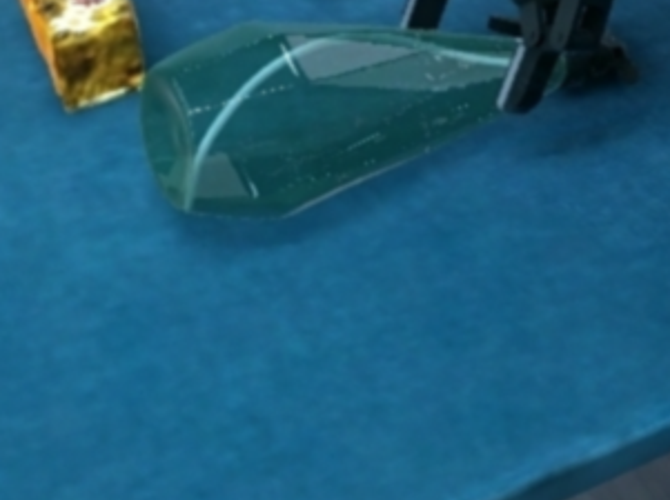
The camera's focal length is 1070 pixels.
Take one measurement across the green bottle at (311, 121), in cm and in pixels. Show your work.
Actual size ≈ 18.2 cm
Edges: (140, 115), (478, 128)
Size in pixels = √((478 − 140)² + (128 − 115)²) = 338 px
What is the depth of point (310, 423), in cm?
44.7
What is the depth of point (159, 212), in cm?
55.9
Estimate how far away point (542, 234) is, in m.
0.54
